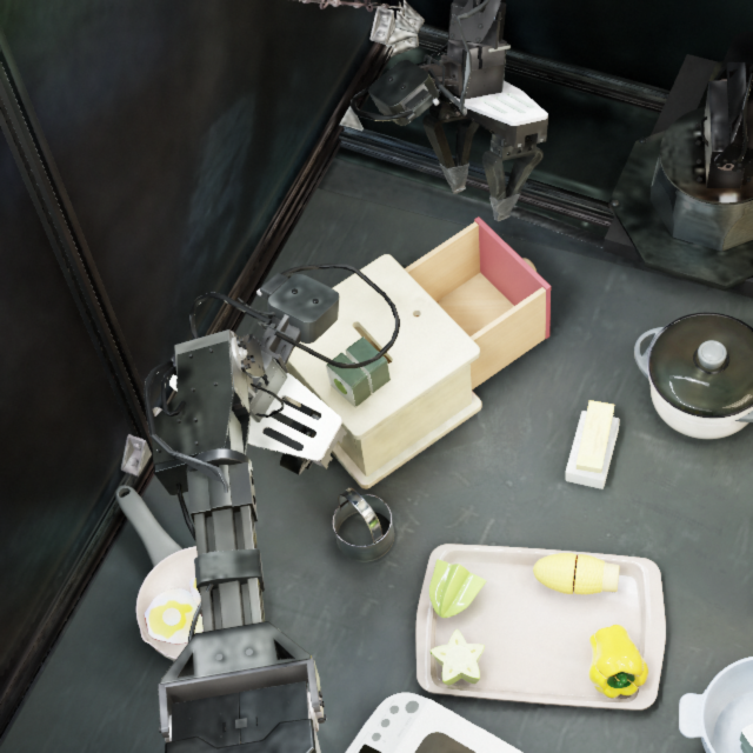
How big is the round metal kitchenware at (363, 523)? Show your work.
Real size ≈ 6.5 cm
Opposite edges: (363, 494), (363, 562)
Apparent size = 562 − 494 = 68 px
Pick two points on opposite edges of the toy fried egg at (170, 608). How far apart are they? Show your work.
Real size ≈ 5.1 cm
Opposite edges: (162, 641), (176, 588)
Apparent size = √((176 − 162)² + (641 − 588)²) = 55 px
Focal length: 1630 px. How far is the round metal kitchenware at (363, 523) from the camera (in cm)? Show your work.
Distance from the camera = focal length × real size ÷ apparent size = 1630 × 6.5 ÷ 68 = 155.8 cm
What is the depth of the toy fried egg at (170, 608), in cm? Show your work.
Distance from the camera = focal length × real size ÷ apparent size = 1630 × 5.1 ÷ 55 = 151.1 cm
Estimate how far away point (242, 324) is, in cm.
171.6
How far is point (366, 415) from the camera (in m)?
1.516
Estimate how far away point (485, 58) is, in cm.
145.9
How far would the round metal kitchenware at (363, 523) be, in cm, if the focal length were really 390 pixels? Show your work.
Distance from the camera = focal length × real size ÷ apparent size = 390 × 6.5 ÷ 68 = 37.3 cm
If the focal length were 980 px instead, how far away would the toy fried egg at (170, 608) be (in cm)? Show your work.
Distance from the camera = focal length × real size ÷ apparent size = 980 × 5.1 ÷ 55 = 90.9 cm
